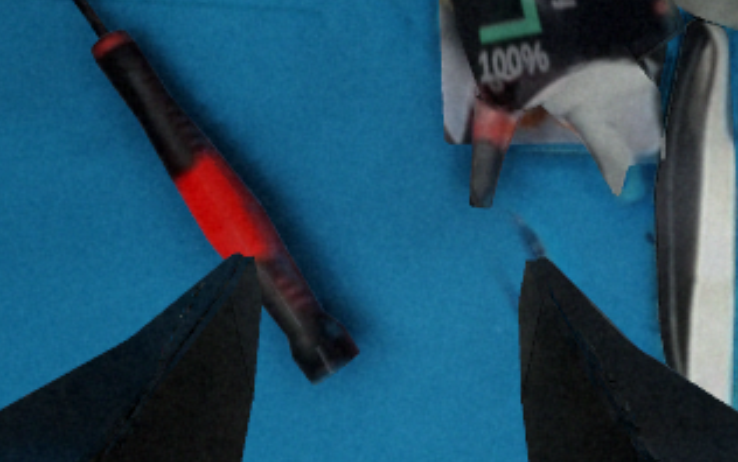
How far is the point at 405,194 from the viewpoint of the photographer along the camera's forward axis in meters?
0.30

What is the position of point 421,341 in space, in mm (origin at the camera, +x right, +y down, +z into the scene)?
(14, 29, 305)

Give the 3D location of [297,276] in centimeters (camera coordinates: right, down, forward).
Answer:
(-1.8, 1.1, 29.4)

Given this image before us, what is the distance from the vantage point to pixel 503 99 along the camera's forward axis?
271 mm

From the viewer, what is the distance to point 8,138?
312 millimetres

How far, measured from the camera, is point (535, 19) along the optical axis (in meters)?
0.26

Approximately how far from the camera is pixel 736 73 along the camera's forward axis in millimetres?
276

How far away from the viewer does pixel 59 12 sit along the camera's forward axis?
0.30 metres

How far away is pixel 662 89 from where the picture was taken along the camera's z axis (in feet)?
0.92

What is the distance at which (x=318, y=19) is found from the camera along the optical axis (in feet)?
0.95

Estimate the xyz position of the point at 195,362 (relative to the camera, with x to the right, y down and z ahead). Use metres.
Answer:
(-0.017, 0.013, 0.114)

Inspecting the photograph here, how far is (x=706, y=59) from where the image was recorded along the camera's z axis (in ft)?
0.89
